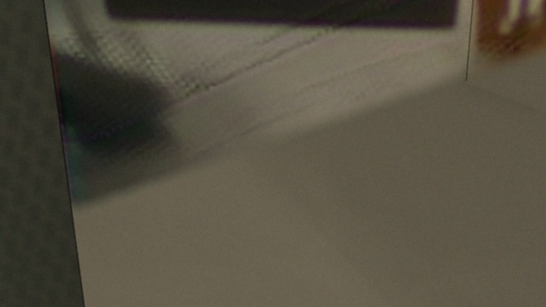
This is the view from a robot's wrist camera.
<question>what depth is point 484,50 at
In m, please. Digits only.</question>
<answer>0.103</answer>
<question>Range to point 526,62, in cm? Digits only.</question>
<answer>10.3</answer>
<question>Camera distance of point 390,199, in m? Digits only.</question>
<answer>0.114</answer>
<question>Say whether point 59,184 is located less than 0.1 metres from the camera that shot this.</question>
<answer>nope</answer>
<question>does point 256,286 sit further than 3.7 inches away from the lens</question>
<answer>yep</answer>
